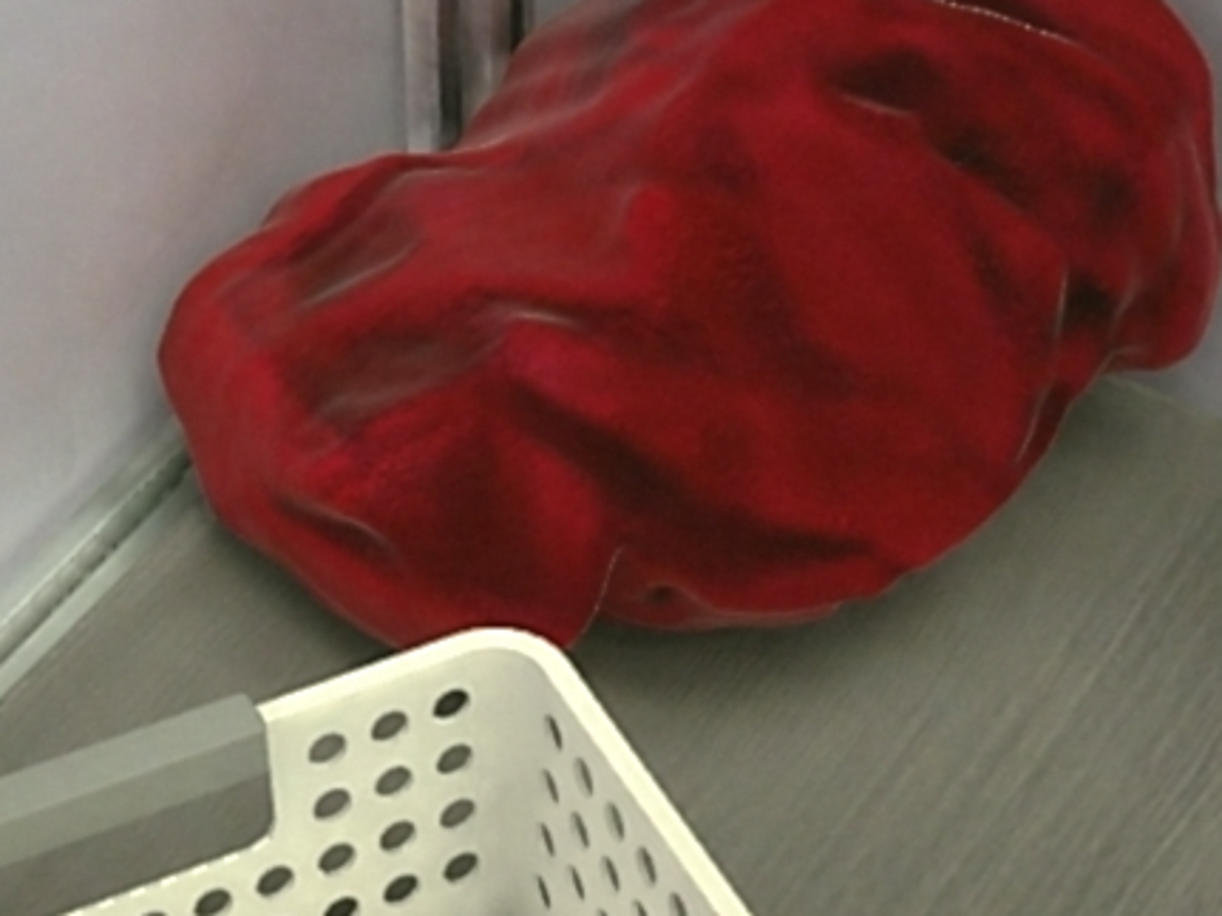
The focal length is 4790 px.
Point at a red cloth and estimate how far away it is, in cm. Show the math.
Position in the image: (625, 259)
Edge pixels: (296, 581), (1173, 8)
Size in pixels = sqrt((1173 - 296)^2 + (581 - 8)^2) = 1048 px
Physical size ≈ 25.5 cm
Distance from the camera = focal length * physical size / size in pixels = 4790 * 25.5 / 1048 = 116.6 cm
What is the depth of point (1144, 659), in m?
1.177
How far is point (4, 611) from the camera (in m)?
1.228
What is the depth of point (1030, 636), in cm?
118.3
